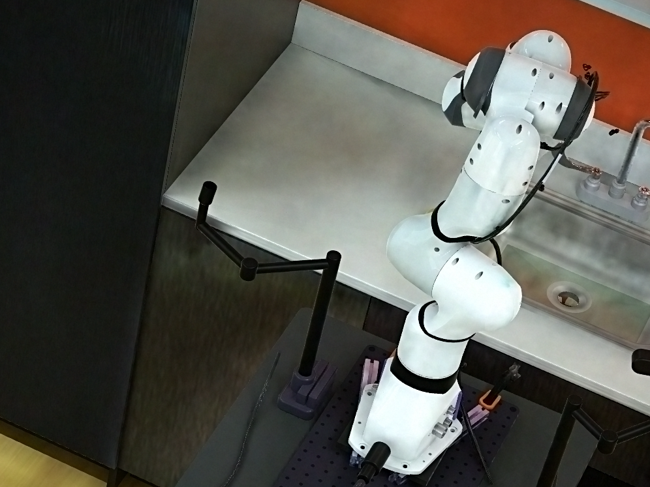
Input: From where this photo was taken, how far away is the faucet handle @ [594, 175]? Answer in m. Reply in plain English.
Output: 4.65 m, roughly.
Input: Checking: how far is the faucet spout @ [635, 141] from my camera right now? Answer in m. Reply in plain English.
Output: Close to 4.58 m.
Input: How far from the camera would you say the spot at pixel [270, 158] is? Answer in m. Reply in plain English.
Output: I'd say 4.60 m.
Input: Where along the depth axis is the spot at pixel [457, 477], counting from the camera? Answer in m. Reply in plain English.
Output: The camera is 4.04 m from the spot at pixel [457, 477].
Input: What's the camera's distance to the spot at pixel [294, 223]? Answer in m. Reply in plain English.
Output: Estimated at 4.47 m.
Input: Find the distance between the spot at pixel [49, 83] and the camera. Answer in m. Reply in plain English.
Output: It's about 4.40 m away.
Input: At what distance from the camera does the spot at pixel [596, 308] appear? Answer in m. Reply in plain English.
Output: Its depth is about 4.61 m.
Input: What distance is the spot at pixel [173, 138] from the camera at? Answer in m. Reply in plain English.
Output: Looks like 4.37 m.
